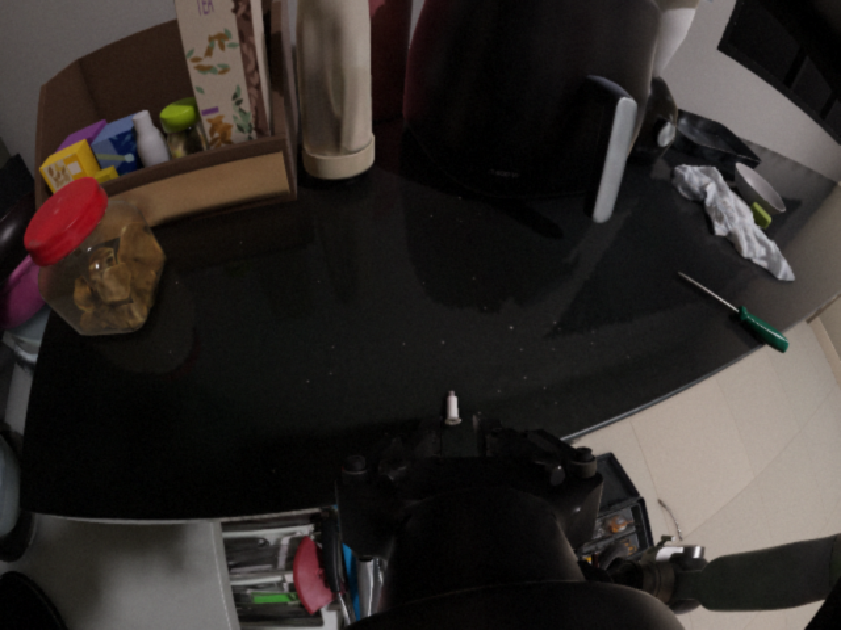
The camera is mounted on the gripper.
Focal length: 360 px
(1) My camera shows the cream cylinder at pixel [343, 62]; should I move up or down in this frame to point straight at it? Use a full sentence.
Solution: From the wrist cam's viewpoint, getting the tool on the cream cylinder means going up.
(2) Along the hand's own axes, what displacement gets it to the spot at pixel [490, 68]? Use a full sentence.
Solution: The hand-frame displacement from the fingertips to the spot at pixel [490, 68] is 3.4 cm right, 27.5 cm up and 3.4 cm forward.
(3) how much sideways and how much vertical for the gripper to target the spot at pixel [273, 402]
Use a full sentence.
Solution: To face the spot at pixel [273, 402] head-on, the hand should translate 12.8 cm left and 0.5 cm up.
(4) How far in front of the end effector tip, along its axis, is the cream cylinder? Use a full sentence.
Solution: The axial distance from the jaws to the cream cylinder is 1.8 cm.
(5) Vertically, in the tool's frame, how far is it from the tool tip's line to the spot at pixel [247, 103]? Use a full sentence.
Solution: According to the wrist camera, the spot at pixel [247, 103] sits relative to the claw's center line at 25.5 cm up.
(6) In which lateral direction, left or right, does the cream cylinder sit relative to the gripper? Use a full sentence.
Solution: To center on the cream cylinder, the arm must translate left.
(7) With respect to the gripper, is the spot at pixel [247, 103] located on the left or on the right? Use a full sentence.
Solution: With respect to the fingers, the spot at pixel [247, 103] is located on the left.
(8) How much more must the gripper move forward for its fingers to be level with the spot at pixel [273, 402]? Use a full sentence.
Solution: The gripper's remaining advance to be level with the spot at pixel [273, 402] is 0.6 cm.
